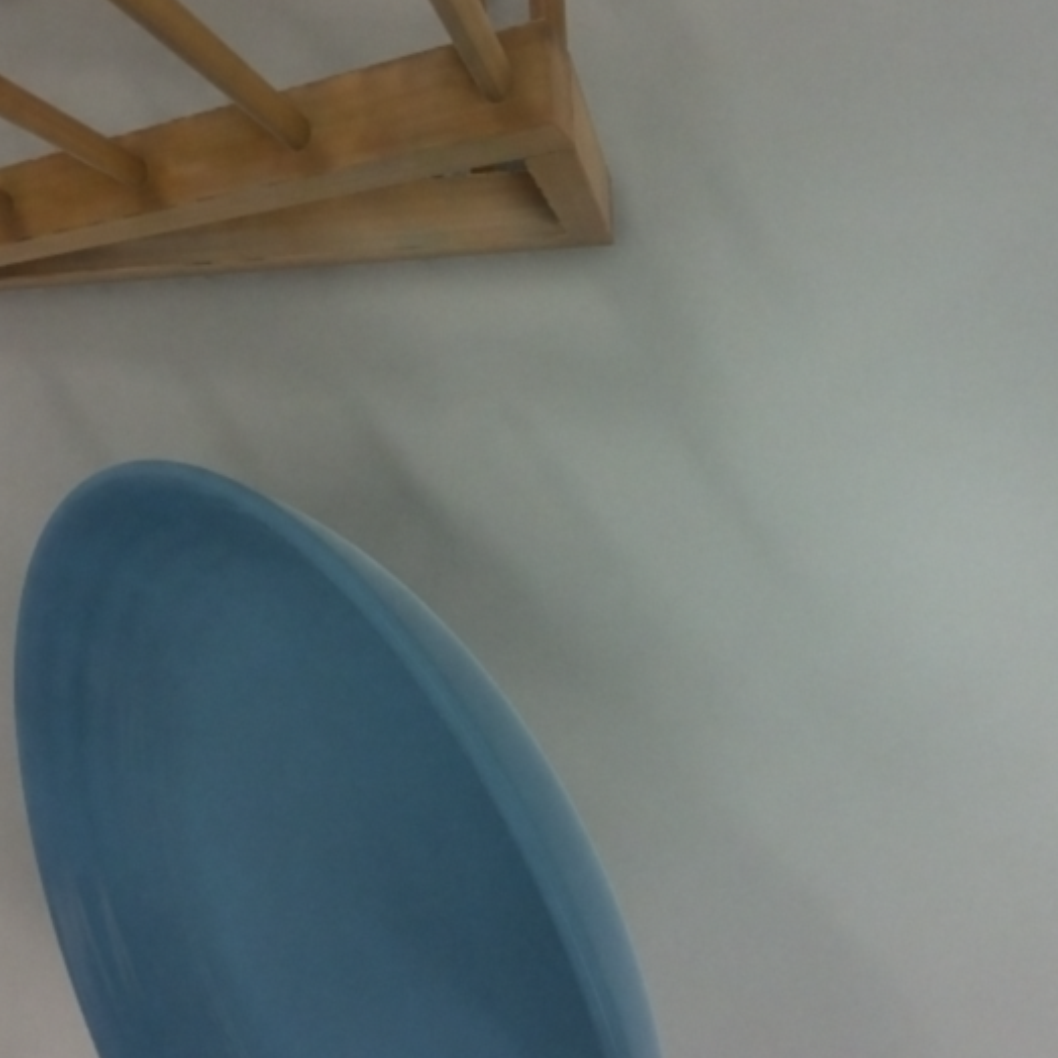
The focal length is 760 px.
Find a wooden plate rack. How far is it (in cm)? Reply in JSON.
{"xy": [120, 204], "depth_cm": 22.1}
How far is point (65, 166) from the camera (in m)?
0.225
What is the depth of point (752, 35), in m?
0.253
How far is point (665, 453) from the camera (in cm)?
28.6
